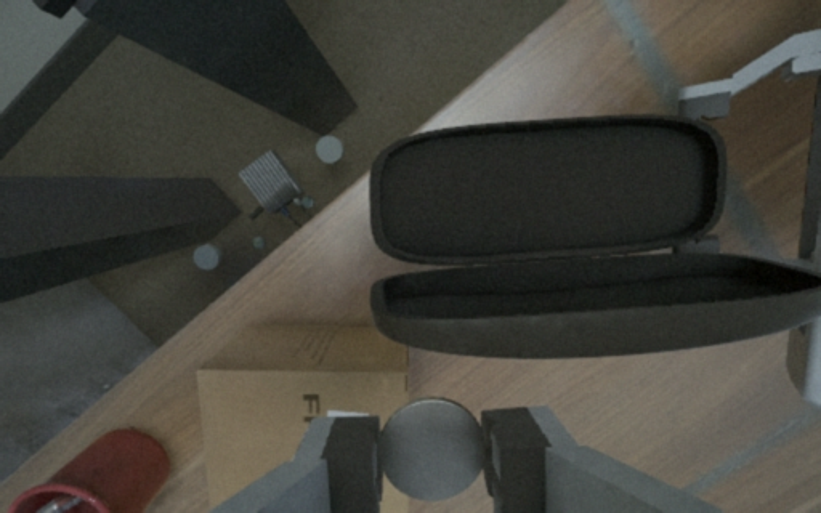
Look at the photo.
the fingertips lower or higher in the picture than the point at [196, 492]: higher
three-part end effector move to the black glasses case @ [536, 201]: right 2.3 in, then up 2.4 in, then forward 3.9 in
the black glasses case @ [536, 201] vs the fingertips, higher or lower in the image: higher
